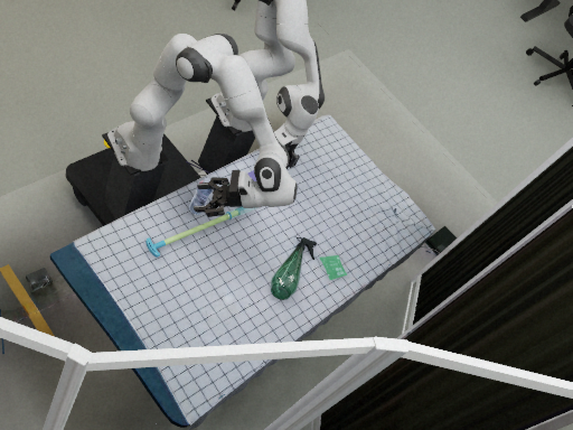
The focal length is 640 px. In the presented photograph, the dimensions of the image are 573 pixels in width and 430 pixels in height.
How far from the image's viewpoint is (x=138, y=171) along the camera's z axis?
95.83 inches

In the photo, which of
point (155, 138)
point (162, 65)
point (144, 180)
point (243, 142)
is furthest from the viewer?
point (243, 142)

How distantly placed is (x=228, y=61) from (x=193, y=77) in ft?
0.387

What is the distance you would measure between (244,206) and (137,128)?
20.85 inches

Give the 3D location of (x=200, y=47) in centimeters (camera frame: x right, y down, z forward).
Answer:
(-25.5, -49.8, 191.2)

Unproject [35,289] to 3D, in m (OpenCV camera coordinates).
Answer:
(-1.081, 0.320, 2.765)

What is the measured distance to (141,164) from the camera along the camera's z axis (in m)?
2.419

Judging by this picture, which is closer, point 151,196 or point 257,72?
point 257,72

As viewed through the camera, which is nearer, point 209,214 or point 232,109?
point 232,109

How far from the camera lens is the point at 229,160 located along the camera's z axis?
2.883m

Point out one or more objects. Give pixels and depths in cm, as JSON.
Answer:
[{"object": "green packet", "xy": [335, 263], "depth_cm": 252.0}, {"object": "green spray bottle", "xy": [281, 278], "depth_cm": 229.7}, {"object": "yellow strip", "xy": [13, 279], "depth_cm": 275.3}]

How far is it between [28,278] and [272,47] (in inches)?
56.11

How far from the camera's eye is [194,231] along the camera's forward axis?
2358 millimetres

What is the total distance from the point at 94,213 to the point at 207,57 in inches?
51.40

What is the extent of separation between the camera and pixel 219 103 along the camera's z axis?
2.710m

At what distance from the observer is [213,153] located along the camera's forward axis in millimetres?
2902

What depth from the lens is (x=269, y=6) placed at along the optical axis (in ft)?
7.679

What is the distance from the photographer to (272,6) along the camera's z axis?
233.6cm
